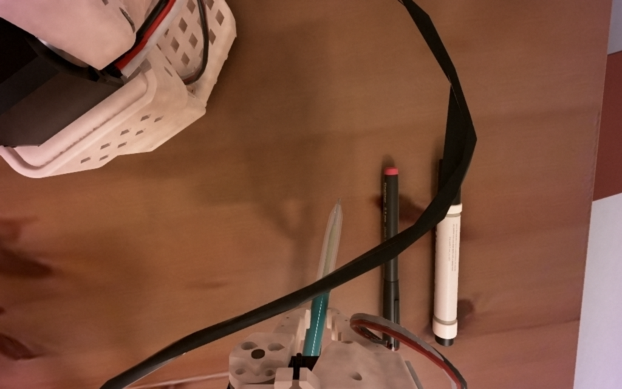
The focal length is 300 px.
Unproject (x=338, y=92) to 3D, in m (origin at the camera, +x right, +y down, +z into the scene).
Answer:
(0.018, -0.067, 0.196)

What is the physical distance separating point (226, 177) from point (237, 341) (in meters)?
0.126

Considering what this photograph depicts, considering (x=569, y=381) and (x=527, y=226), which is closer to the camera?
(x=527, y=226)

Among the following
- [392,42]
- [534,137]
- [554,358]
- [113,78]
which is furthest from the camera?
[554,358]

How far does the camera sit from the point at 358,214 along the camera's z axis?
215 mm

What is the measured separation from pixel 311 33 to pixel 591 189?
0.768 ft

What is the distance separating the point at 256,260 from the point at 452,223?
13.9cm

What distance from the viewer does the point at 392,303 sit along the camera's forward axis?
0.217 meters

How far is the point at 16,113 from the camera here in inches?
2.70

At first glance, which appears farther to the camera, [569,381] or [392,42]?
[569,381]

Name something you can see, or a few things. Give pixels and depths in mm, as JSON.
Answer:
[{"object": "white marker", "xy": [449, 331], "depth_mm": 220}, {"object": "black pen", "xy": [390, 177], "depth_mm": 201}, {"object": "teal pen", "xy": [326, 267], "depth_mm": 179}]

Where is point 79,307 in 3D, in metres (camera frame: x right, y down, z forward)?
(-0.165, 0.080, 0.214)

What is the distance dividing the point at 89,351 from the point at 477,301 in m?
0.297

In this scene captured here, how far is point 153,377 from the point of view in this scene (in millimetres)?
230

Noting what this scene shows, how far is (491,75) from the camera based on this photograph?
0.201 m

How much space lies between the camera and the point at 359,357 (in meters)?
0.107

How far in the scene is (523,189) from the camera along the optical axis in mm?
220

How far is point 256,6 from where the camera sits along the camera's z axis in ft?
0.599
